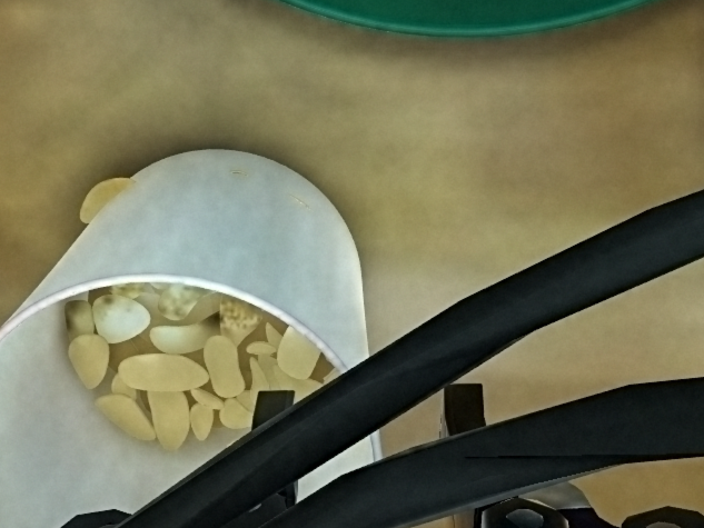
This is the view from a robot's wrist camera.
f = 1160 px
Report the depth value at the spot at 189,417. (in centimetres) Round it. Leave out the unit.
25
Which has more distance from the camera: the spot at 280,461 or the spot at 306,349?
spot at 306,349
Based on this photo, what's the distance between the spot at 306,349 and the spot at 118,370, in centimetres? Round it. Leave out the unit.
4
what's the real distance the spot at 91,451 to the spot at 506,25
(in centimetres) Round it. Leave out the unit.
12
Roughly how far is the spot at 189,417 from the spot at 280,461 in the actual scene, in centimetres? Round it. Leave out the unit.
18
